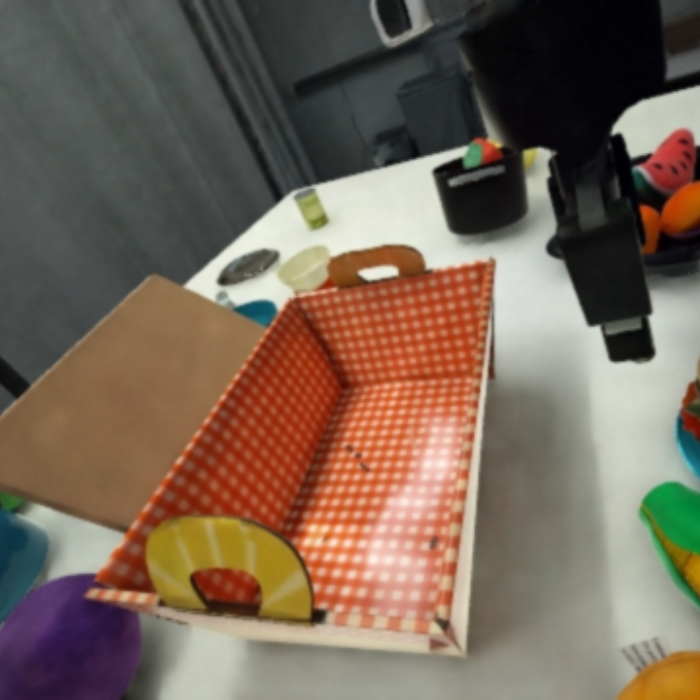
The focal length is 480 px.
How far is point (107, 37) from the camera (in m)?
1.360
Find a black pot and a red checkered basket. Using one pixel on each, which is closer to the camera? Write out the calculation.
Black pot: at (475, 191), depth ≈ 55.7 cm
Red checkered basket: at (364, 372), depth ≈ 42.5 cm
Depths: 42.5 < 55.7
Closer: red checkered basket
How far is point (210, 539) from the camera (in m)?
0.188
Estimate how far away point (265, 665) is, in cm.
27.2
